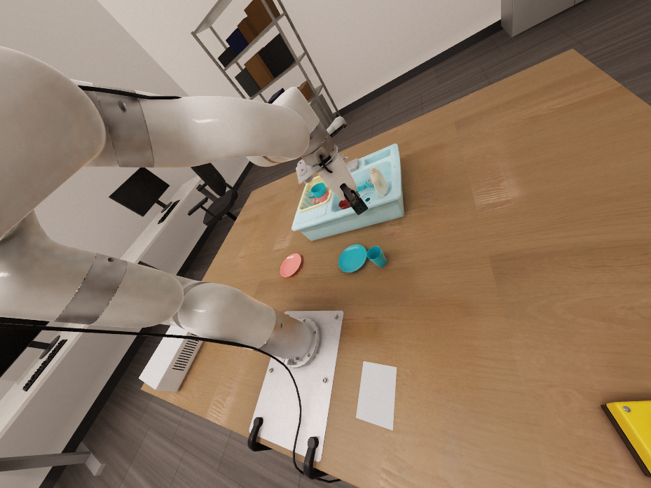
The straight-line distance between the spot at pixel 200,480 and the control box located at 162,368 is 1.188 m.
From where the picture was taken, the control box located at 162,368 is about 0.771 m away.
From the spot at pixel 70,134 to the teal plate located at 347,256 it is 0.579 m.
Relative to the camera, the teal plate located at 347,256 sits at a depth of 0.680 m.
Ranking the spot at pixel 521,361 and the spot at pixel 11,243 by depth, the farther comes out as the spot at pixel 521,361.
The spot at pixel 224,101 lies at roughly 0.289 m from the camera.
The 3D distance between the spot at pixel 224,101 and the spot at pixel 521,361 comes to 0.595 m.
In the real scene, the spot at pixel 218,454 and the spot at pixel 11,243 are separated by 1.764 m, point to point.
